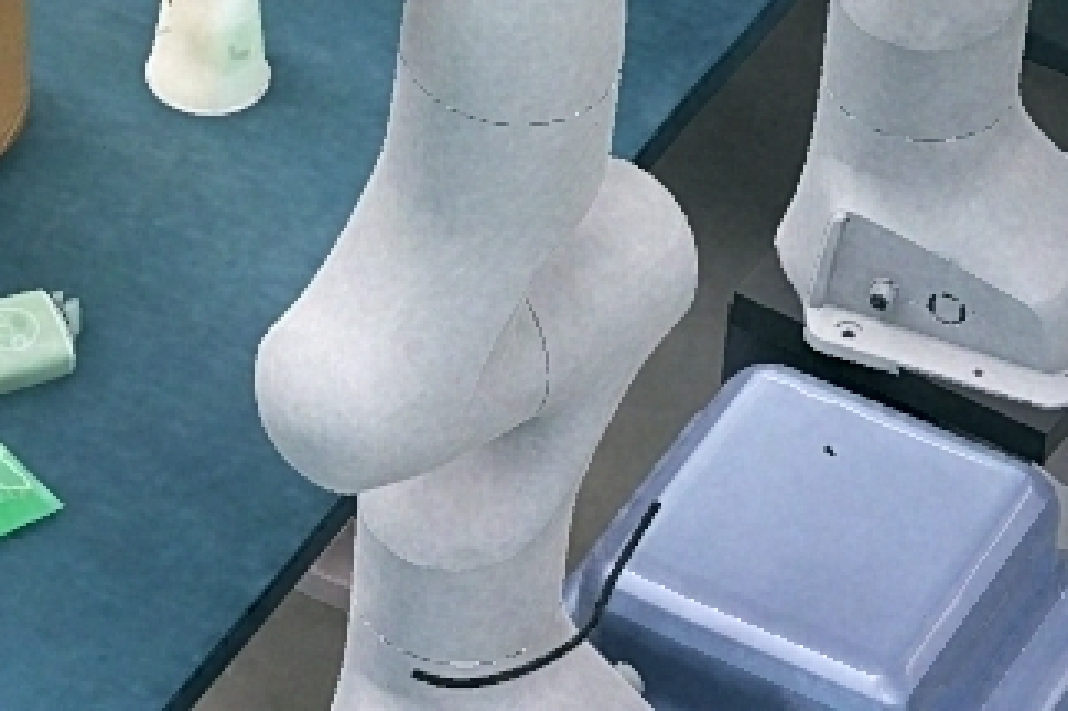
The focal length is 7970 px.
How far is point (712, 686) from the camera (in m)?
4.377
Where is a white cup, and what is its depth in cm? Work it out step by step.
Location: (209, 81)
Edges: (159, 26), (260, 26)
Size in pixels = 260 - 159 = 101 px
Actual size: about 5.9 cm
Depth = focal length * actual size / size in pixels = 7970 * 5.9 / 101 = 465.6 cm
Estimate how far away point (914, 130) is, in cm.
446.7
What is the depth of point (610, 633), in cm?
440.0
